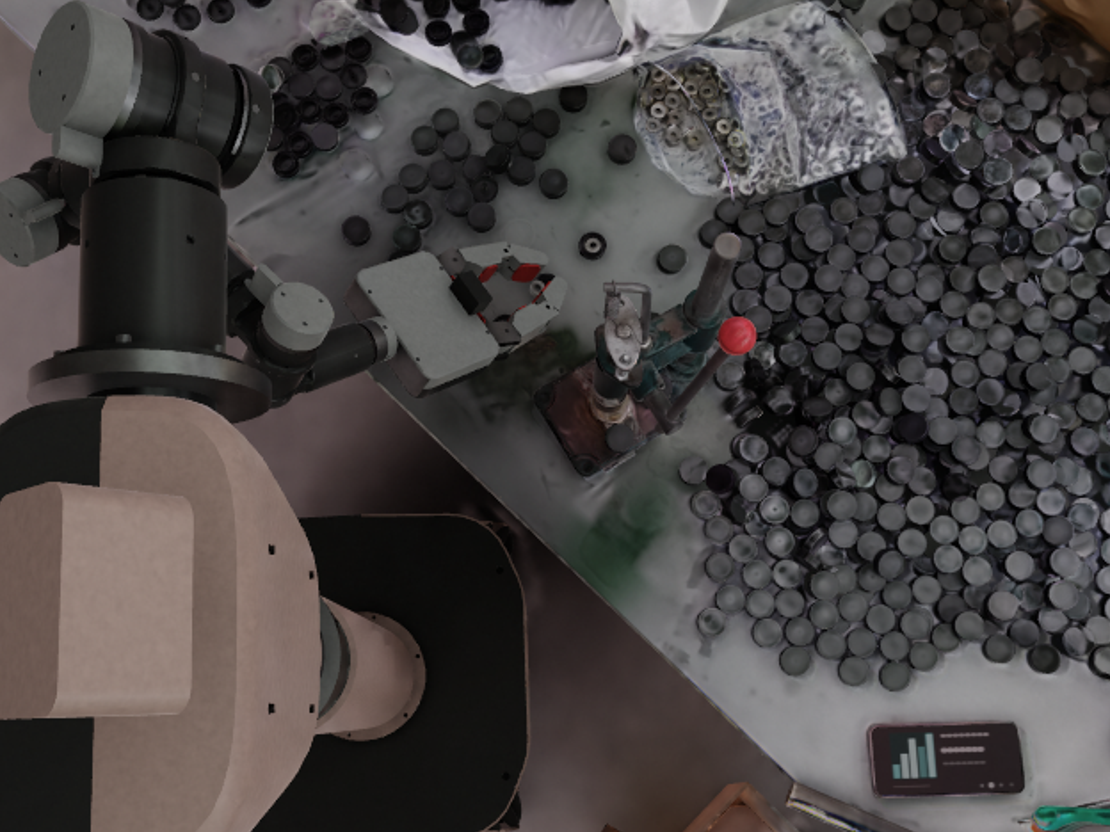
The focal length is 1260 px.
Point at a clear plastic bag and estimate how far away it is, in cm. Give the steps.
Position in the image: (765, 70)
Edges: (645, 141), (875, 75)
Apparent size = √((875 − 645)² + (141 − 75)²) = 239 px
True size ≈ 28.6 cm
Depth = focal length × true size ÷ apparent size = 1260 × 28.6 ÷ 239 = 150.8 cm
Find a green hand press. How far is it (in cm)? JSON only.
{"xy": [630, 340], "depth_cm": 120.7}
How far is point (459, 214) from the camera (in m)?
1.532
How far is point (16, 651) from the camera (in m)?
0.587
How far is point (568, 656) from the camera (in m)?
2.130
